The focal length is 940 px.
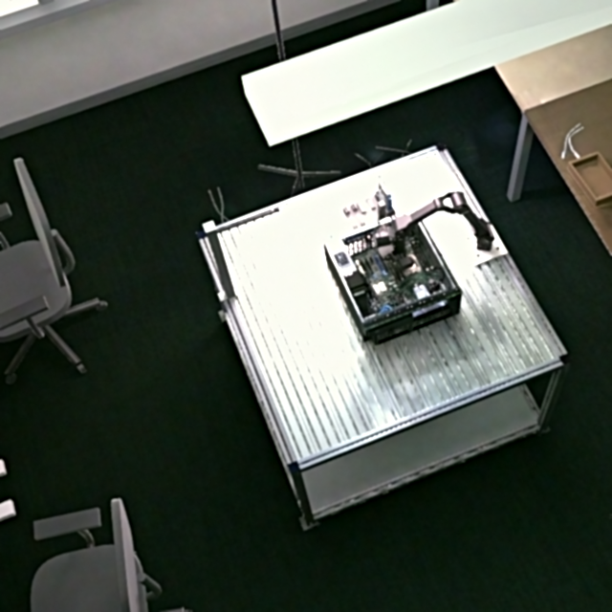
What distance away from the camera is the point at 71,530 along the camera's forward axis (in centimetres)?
371.5

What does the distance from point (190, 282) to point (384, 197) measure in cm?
141.9

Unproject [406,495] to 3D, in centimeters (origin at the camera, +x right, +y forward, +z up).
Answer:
(47.0, 437.6, -88.4)

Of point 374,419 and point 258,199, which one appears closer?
point 374,419

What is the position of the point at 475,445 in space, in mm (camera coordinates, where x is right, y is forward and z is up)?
(778, 4309, -638)

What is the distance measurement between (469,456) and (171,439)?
4.728 feet

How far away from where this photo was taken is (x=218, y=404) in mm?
4681

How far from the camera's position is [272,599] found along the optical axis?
13.786 ft

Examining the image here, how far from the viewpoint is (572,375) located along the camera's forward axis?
4.59 meters

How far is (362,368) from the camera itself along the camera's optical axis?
3.79 meters

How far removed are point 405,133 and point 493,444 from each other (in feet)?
6.50

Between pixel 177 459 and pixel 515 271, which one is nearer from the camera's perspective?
pixel 515 271

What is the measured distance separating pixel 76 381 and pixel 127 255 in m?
0.77

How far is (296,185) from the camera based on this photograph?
5.03m

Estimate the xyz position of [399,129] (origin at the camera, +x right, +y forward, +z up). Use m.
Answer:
(0.537, 5.418, 1.017)

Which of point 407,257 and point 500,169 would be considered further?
point 500,169

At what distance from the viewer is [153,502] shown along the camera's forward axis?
14.652 feet

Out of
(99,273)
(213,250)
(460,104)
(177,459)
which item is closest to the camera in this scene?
(213,250)

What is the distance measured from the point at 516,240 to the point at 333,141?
1.21 metres

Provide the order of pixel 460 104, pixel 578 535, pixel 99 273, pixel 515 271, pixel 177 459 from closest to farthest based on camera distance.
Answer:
pixel 515 271 < pixel 578 535 < pixel 177 459 < pixel 99 273 < pixel 460 104

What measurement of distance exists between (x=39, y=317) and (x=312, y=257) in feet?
4.50

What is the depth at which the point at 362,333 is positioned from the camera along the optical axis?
12.384 ft

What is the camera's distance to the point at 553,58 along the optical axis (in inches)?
180.67
